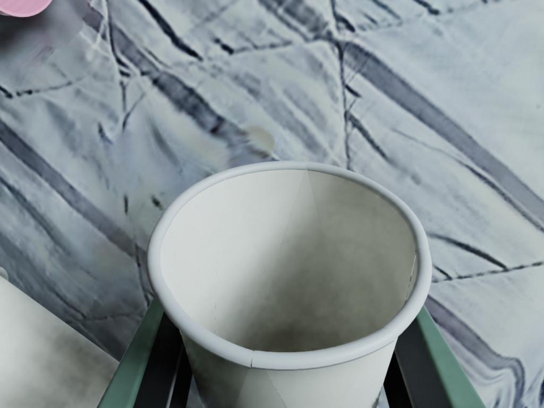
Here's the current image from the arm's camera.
I need the distance from the fingertips to the white paper cup located at column 330, row 248.
A: 2.6 centimeters B: 4.5 centimeters
A
I need the distance from the fingertips to the point at column 255, row 333. (in centimetres)
2.5 centimeters
I need the distance from the fingertips to the point at column 227, row 322.
A: 1.0 centimeters B: 2.2 centimeters
B
I need the distance from the fingertips to the point at column 285, row 321.
A: 2.1 centimeters B: 4.0 centimeters
A
